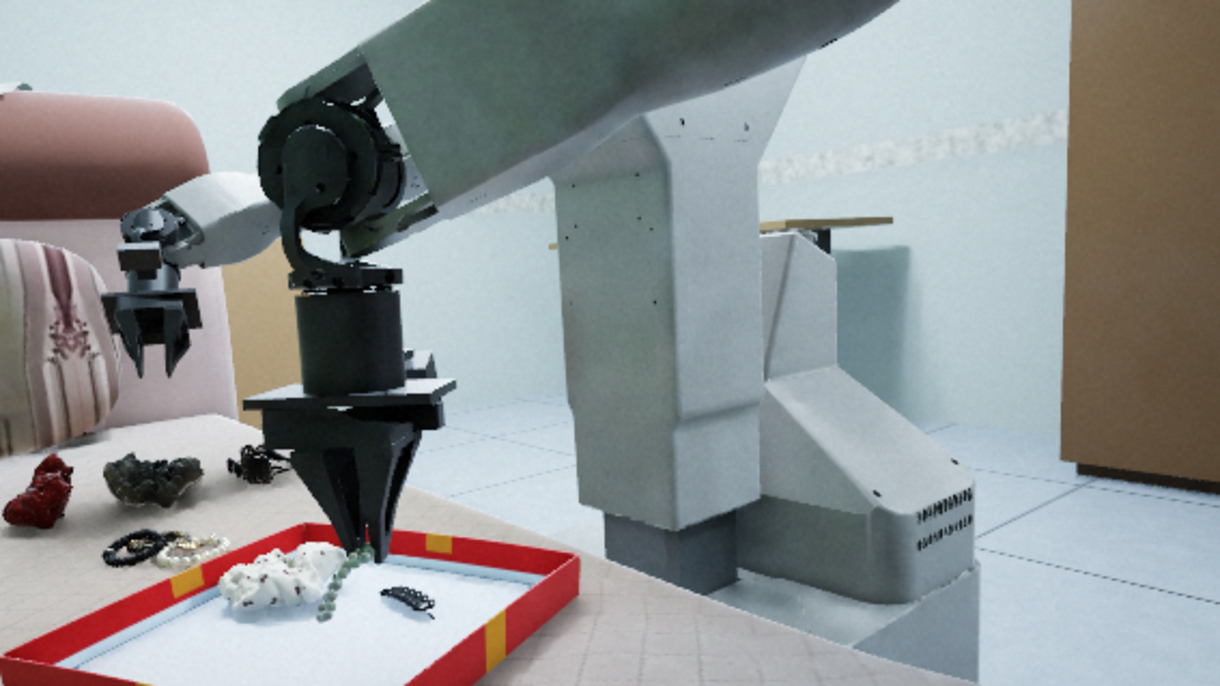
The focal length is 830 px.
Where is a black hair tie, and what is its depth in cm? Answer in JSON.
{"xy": [106, 555], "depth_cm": 77.9}
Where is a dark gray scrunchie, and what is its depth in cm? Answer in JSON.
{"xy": [130, 476], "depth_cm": 96.3}
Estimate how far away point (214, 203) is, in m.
1.078
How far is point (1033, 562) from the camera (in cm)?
162.7
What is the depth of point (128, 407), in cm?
154.8
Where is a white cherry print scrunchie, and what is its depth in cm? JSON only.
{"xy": [246, 581], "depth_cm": 60.7}
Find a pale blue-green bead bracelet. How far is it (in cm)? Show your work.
Location: (356, 564)
Edges: (316, 620), (369, 542)
Span in pixels = √((369 - 316)² + (620 - 542)²) = 94 px
True span ≈ 5.0 cm
Distance from the camera = focal length · true span / span in pixels = 830 · 5.0 / 94 = 44.1 cm
